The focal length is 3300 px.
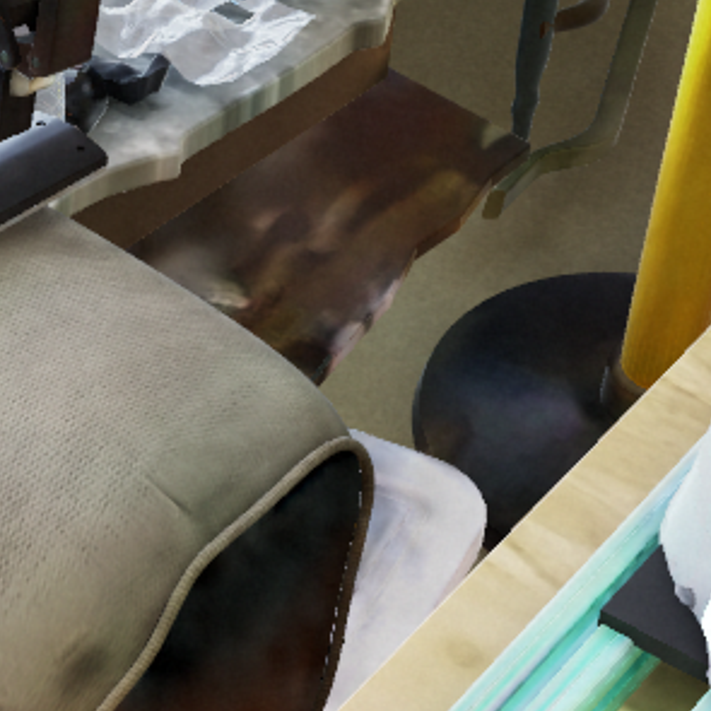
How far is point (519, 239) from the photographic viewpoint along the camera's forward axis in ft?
8.949

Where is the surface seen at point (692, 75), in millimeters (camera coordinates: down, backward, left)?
(-194, -2290, -234)

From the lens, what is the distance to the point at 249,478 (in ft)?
4.718

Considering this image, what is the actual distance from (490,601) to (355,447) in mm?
176

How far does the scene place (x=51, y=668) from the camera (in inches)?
54.92

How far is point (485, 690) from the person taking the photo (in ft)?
4.086

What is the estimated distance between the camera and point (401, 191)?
215.1 centimetres

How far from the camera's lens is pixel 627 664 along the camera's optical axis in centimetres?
127.7

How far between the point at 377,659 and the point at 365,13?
43.9cm

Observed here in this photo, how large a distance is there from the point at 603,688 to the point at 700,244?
1.132m

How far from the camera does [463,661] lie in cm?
130.8

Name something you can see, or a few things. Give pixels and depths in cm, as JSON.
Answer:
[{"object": "translucent bag", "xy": [157, 27], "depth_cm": 182.3}]

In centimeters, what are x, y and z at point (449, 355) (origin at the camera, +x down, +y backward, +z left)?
(0.0, -254.4, -7.2)

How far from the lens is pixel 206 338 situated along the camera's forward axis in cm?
148.4
